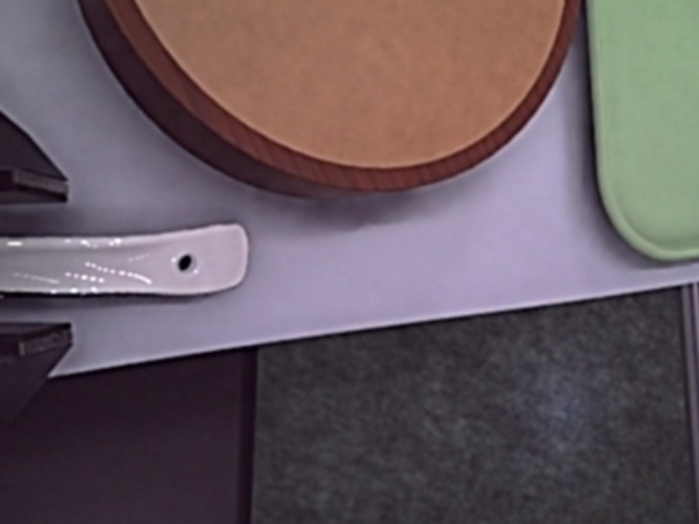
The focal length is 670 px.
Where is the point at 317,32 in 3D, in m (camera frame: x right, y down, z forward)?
(-0.008, -0.056, 0.165)

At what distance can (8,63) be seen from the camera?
0.172 metres

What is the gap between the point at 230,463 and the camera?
0.591 m

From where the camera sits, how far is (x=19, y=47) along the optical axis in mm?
173

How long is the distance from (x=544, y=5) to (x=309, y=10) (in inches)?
2.85

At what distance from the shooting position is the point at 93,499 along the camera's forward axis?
0.547 meters

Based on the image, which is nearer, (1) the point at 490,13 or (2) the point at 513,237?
(1) the point at 490,13

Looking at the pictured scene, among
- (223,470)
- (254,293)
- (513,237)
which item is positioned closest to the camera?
(254,293)

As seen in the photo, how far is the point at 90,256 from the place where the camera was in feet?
0.550

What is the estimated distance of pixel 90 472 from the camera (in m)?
0.546

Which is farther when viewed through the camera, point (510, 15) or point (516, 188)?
point (516, 188)

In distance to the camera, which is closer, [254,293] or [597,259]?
[254,293]

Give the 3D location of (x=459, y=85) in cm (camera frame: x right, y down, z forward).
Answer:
(3.0, -4.8, 18.1)

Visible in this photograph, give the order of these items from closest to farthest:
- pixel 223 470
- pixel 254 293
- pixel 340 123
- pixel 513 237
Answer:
pixel 340 123, pixel 254 293, pixel 513 237, pixel 223 470

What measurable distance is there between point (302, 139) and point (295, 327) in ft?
0.206

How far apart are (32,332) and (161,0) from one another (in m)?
0.078

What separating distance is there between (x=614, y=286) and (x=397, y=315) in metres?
0.093

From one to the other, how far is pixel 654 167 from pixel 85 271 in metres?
0.203

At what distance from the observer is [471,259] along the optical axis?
0.745 ft

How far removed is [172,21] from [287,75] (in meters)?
0.028

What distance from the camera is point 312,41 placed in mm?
165

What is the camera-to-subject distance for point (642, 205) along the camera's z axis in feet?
0.818

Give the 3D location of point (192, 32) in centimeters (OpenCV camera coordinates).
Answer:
(-3.5, -5.2, 15.3)
